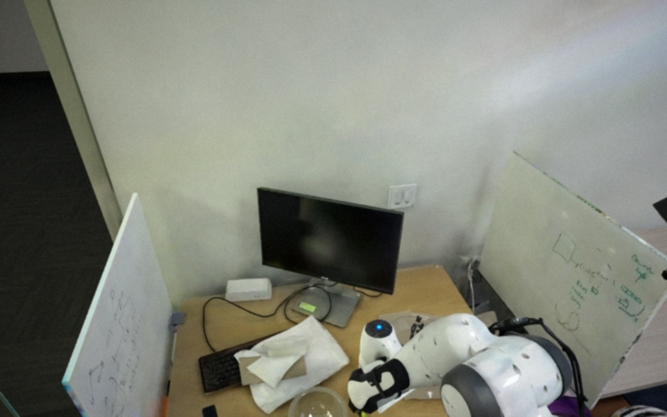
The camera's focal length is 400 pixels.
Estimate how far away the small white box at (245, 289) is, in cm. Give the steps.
Actual span ~ 18.3 cm
Endpoints: (226, 290), (271, 288)
Span in the image = sqrt((271 - 226)**2 + (290 - 288)**2) = 45 px
Depth = focal length * actual span / span in the image = 400 * 18.3 / 45 = 162.7 cm
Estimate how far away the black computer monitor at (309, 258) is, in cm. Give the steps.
Actual span ~ 52.9 cm
Endpoints: (261, 250), (396, 274)
Span in the image = sqrt((396 - 261)**2 + (274 - 250)**2) = 137 px
Depth = focal length * actual span / span in the image = 400 * 52.9 / 137 = 154.5 cm
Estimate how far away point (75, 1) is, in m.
1.119
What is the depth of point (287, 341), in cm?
136.6
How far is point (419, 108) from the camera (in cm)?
150.2
